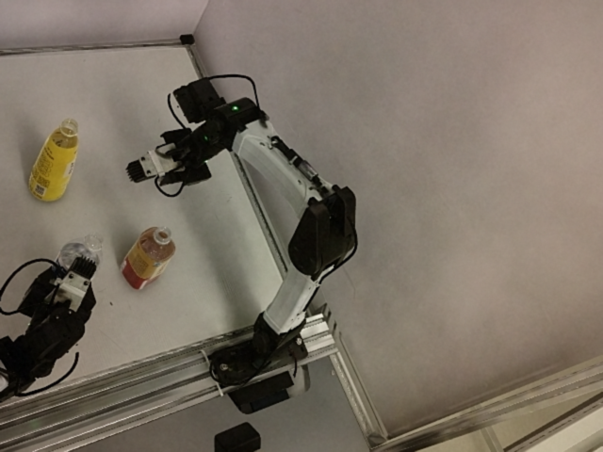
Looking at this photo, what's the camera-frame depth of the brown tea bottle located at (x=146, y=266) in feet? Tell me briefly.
4.3 feet or so.
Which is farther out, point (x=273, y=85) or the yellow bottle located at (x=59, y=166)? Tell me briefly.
I think point (x=273, y=85).
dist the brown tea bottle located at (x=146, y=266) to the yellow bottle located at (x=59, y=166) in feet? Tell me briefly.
Around 0.8 feet.
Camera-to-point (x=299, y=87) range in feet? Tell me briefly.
Roughly 4.8 feet from the viewpoint.
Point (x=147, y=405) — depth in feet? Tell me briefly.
4.2 feet.
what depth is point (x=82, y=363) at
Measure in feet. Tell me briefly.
Its depth is about 4.2 feet.
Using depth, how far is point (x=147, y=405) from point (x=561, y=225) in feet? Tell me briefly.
I get 2.5 feet.
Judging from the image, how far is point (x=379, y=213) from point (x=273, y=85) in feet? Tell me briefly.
1.3 feet
